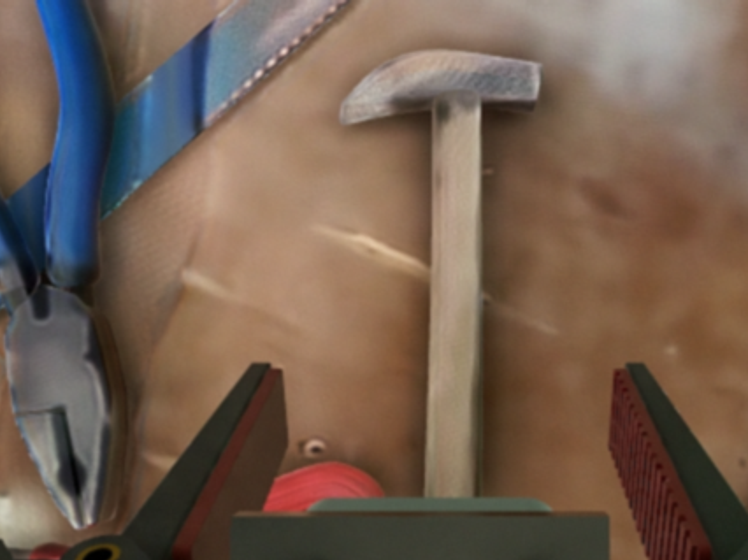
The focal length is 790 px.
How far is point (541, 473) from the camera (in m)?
0.268
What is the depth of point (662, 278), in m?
0.274
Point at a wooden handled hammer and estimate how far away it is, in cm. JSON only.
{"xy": [455, 190], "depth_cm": 25.9}
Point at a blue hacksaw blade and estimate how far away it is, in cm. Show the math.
Position in the image: (236, 44)
Opposite edges: (173, 53), (224, 111)
Apparent span = √((224 - 173)² + (111 - 53)²) = 77 px
Physical span ≈ 2.7 cm
Depth = focal length · physical span / apparent span = 790 · 2.7 / 77 = 27.7 cm
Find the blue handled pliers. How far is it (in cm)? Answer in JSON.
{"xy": [79, 360], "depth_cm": 25.4}
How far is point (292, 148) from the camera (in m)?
0.277
